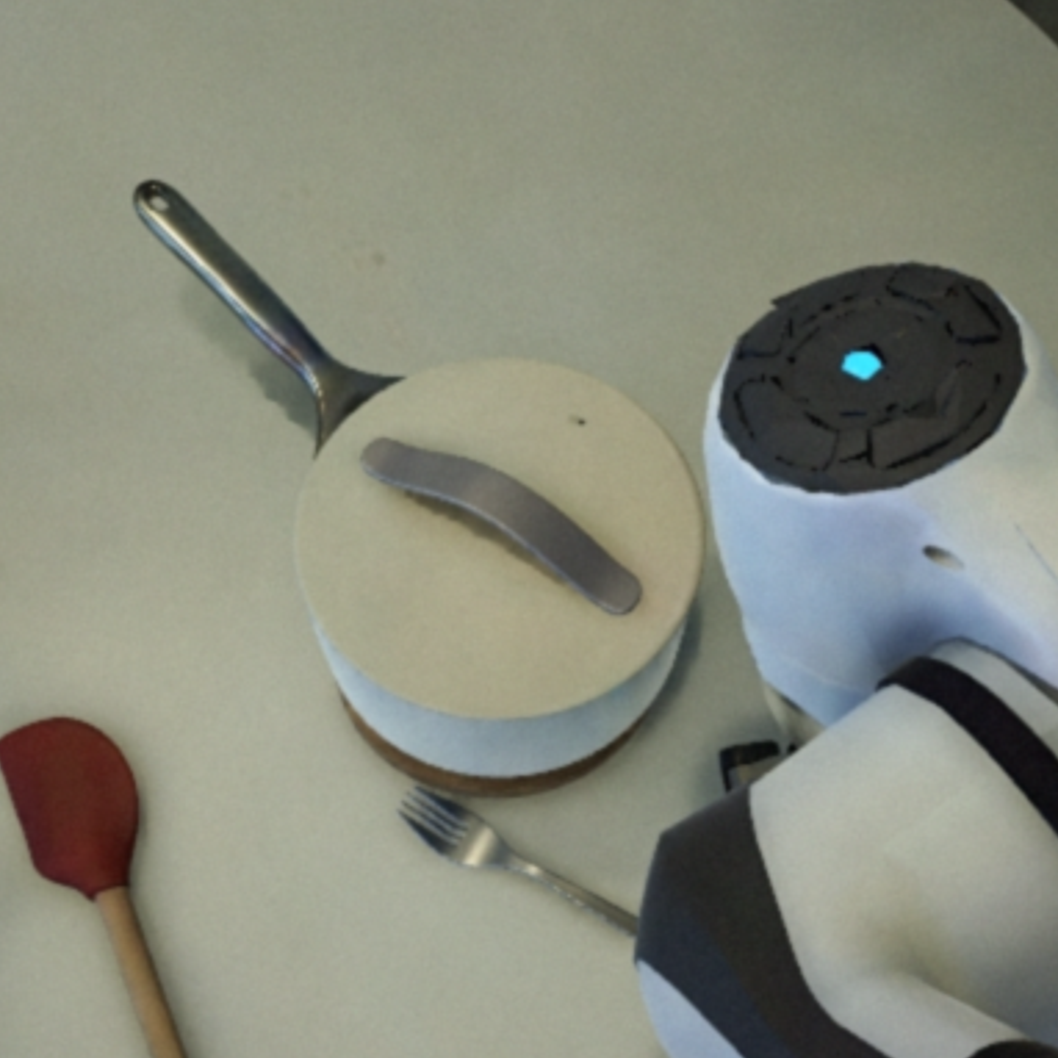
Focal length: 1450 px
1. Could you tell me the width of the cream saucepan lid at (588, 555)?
20.0 centimetres
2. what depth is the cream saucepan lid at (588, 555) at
68.5 centimetres
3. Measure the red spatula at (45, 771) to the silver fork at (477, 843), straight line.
23.2 centimetres
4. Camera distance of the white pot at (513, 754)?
70.9 centimetres
